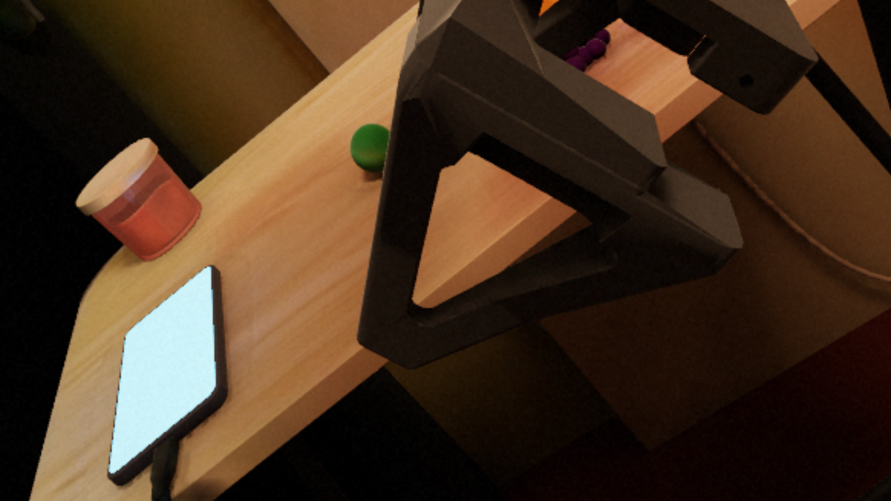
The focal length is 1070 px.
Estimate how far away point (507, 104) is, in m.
0.174
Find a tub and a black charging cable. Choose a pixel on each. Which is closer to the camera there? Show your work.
Tub: at (146, 218), depth ≈ 76.3 cm
Black charging cable: at (166, 463), depth ≈ 50.1 cm
Comparison: 50.1 < 76.3
Closer: black charging cable
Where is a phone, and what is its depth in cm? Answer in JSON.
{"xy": [159, 370], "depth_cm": 58.9}
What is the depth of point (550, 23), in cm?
30.1
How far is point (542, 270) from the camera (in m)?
0.207
